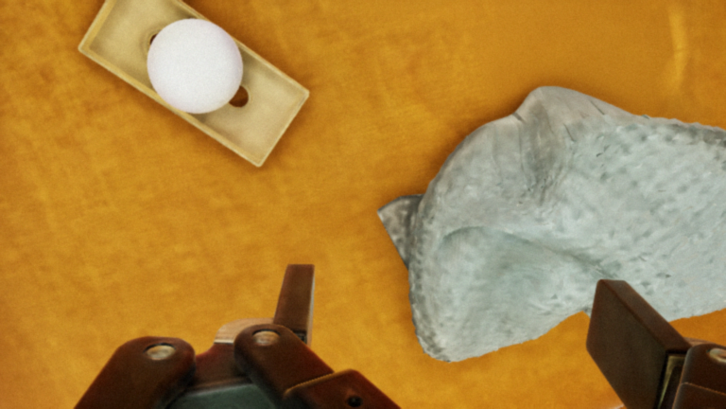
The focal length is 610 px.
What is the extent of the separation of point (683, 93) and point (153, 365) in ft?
0.883

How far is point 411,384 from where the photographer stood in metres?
0.313

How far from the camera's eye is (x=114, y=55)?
25.6 centimetres

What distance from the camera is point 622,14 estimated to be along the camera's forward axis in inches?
10.64

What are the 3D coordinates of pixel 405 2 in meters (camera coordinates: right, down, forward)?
(0.018, -0.087, 0.262)

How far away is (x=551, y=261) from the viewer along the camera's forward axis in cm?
22.7

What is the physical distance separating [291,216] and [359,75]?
0.071m

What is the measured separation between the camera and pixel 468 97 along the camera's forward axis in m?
0.274

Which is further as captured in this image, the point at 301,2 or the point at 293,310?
the point at 301,2

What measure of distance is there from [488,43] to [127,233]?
184 millimetres

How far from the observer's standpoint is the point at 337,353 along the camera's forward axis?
0.303 m

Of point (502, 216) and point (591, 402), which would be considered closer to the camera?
point (502, 216)

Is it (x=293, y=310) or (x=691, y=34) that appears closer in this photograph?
(x=293, y=310)

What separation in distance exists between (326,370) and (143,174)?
7.73 inches

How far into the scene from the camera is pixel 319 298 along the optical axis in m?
0.293

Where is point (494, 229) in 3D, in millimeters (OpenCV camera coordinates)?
(49, 9, 228)

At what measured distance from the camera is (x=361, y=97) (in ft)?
0.887
